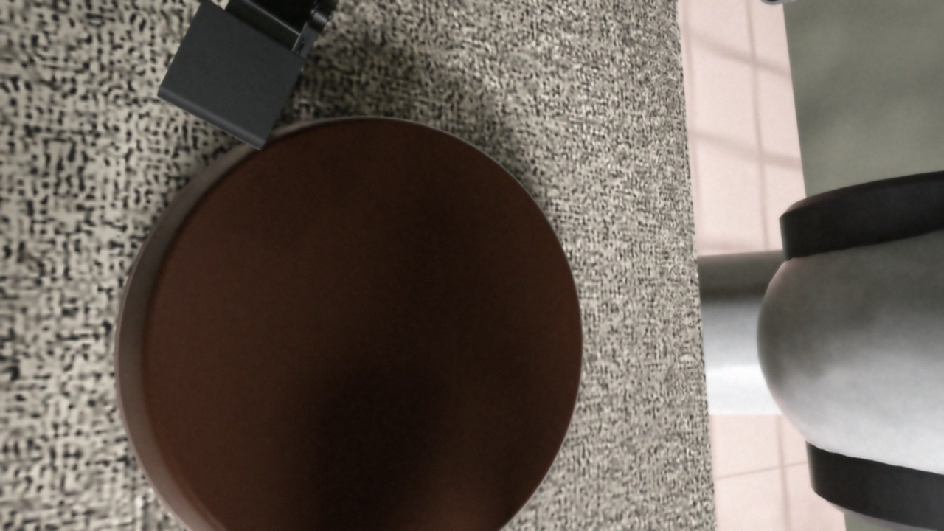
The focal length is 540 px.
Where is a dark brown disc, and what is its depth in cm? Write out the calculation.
Pixel: (300, 281)
Edges: (116, 323), (582, 323)
Size in the image = 582 − 116 = 466 px
Actual size ≈ 14.7 cm
Depth = focal length × actual size / size in the image = 540 × 14.7 / 466 = 17.0 cm
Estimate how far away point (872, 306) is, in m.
0.23
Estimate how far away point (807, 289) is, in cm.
25.2
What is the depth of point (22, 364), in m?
0.14
